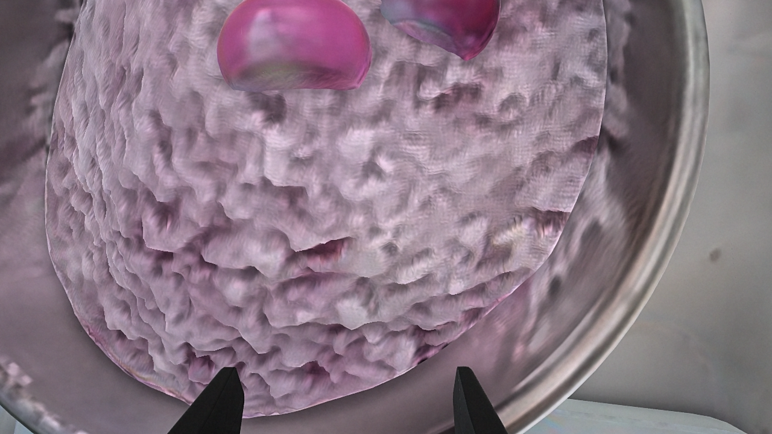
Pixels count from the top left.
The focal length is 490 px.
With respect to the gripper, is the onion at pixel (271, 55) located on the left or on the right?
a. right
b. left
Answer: b
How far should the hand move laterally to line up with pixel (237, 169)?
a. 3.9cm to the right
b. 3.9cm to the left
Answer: b
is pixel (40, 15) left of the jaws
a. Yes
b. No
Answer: a
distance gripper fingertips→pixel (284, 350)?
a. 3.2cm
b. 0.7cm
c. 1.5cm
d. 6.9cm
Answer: d
